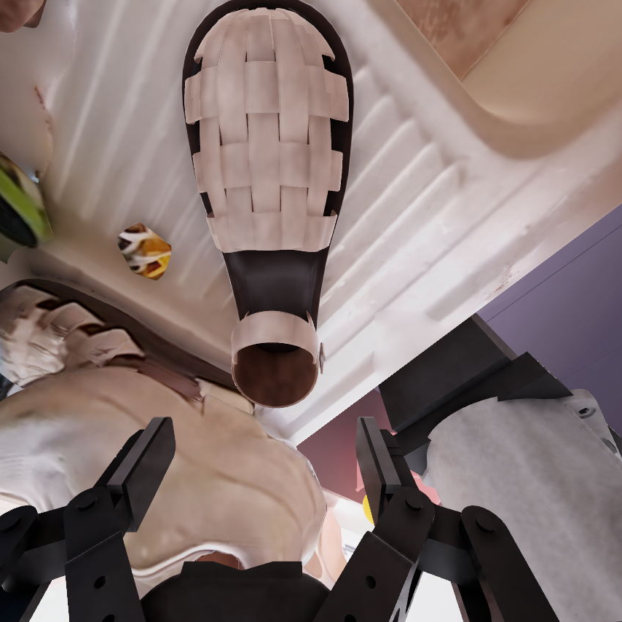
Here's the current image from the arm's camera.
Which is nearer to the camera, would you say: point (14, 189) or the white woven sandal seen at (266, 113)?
In the depth comparison of point (14, 189) and the white woven sandal seen at (266, 113), the closer one is the white woven sandal seen at (266, 113).
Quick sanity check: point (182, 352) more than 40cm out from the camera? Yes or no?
No.
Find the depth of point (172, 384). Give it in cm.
Along the camera's viewing axis, point (172, 384) is 26.3cm out.
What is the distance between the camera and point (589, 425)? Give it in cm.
The estimated depth of point (589, 425) from the camera is 30.0cm.
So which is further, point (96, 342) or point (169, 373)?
Given point (96, 342) and point (169, 373), the farther one from the lens is point (169, 373).
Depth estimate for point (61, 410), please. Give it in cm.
Relative to the camera, point (61, 410) sits at a depth of 17.3cm.
